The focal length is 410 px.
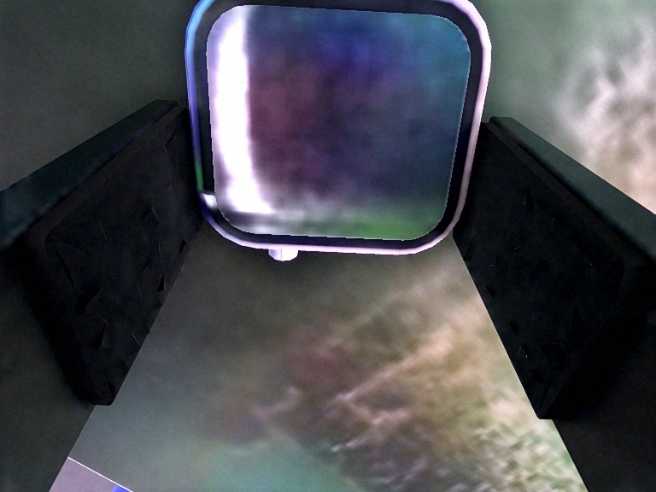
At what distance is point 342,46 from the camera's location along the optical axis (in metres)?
0.063

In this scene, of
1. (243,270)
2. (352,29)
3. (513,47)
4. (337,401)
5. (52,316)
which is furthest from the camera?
(337,401)

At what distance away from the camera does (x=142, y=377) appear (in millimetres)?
126

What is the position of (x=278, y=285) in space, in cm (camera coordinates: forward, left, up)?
(11.1, 1.4, -1.1)

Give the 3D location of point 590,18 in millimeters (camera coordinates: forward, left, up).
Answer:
(83, -53, 46)

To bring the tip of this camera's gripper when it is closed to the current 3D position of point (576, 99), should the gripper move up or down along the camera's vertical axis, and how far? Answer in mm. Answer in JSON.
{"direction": "up", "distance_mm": 19}

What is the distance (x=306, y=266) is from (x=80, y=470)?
1.575 meters

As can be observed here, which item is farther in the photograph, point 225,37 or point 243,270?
point 243,270

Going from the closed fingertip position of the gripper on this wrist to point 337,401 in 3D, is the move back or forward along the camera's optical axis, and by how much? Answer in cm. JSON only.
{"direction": "forward", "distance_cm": 5.1}

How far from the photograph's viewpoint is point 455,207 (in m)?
0.074

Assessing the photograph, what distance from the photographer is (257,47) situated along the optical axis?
0.063 metres

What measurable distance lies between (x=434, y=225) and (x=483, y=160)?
0.014m

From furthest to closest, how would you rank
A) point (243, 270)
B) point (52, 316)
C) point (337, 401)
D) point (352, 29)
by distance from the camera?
point (337, 401) > point (243, 270) > point (352, 29) > point (52, 316)

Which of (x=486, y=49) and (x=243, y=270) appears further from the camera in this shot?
(x=243, y=270)

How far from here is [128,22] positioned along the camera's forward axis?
0.084 meters

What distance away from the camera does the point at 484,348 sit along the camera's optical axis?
0.121 metres

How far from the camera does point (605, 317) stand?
39mm

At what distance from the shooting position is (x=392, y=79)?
6.5cm

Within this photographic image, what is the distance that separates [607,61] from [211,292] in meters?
0.108

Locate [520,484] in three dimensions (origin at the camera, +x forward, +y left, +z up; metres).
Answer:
(0.148, -0.070, -0.086)

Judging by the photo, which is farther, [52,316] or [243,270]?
[243,270]

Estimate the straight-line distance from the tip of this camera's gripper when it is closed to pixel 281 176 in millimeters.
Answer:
12

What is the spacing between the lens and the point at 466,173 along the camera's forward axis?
0.237ft

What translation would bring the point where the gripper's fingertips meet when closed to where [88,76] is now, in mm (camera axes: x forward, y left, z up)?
(10, 52, 23)

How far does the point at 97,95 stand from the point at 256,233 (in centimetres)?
5.1

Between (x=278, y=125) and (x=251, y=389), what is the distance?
90 mm

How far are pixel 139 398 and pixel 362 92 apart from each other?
0.117m
